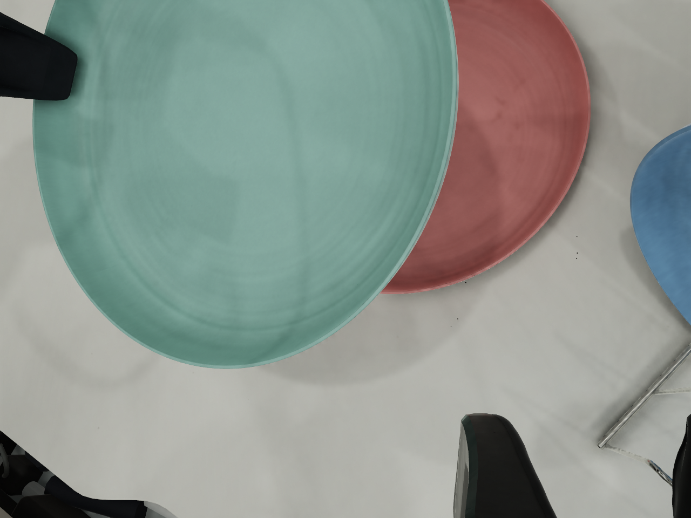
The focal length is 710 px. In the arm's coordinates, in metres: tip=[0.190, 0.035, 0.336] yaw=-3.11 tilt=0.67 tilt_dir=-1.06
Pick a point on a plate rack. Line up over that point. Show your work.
Plate rack: at (630, 413)
Going straight down, the gripper lands at: (581, 452)
Offset right in the picture ≈ 0.025 m
Offset up in the picture ≈ 0.017 m
Picture right, in the arm's axes = (cos(yaw), sin(yaw)) = (cos(-3.11), sin(-3.11)) = (-1.000, -0.032)
Picture up, in the arm's axes = (-sin(yaw), cos(yaw)) = (0.032, -1.000)
Move = offset right × picture right + offset up × picture up = 0.025 × (-1.000, -0.032) + 0.017 × (0.032, -1.000) = (-0.024, -0.018) m
Goal = tip + move = (0.190, 0.035) + (-0.024, -0.018) = (0.166, 0.017) m
Distance to move = √((-0.024)² + (-0.018)²) = 0.030 m
Lined up before moving (within 0.02 m)? 0.030 ≥ 0.02, so no
